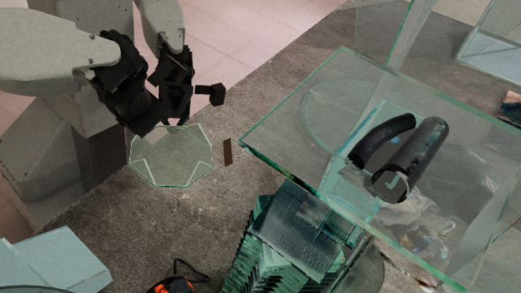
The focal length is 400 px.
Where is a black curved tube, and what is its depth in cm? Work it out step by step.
Pixel: (419, 147)
Edge pixels: (400, 146), (427, 166)
Span in the image = √((427 − 400)² + (166 − 146)²) = 34 px
Physical span ≈ 3.6 cm
Distance = focal length × physical span ÷ span in the image = 400 × 3.6 ÷ 34 = 42.4 cm
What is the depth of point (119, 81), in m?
0.538
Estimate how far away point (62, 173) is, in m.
1.348
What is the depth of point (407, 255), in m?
0.395
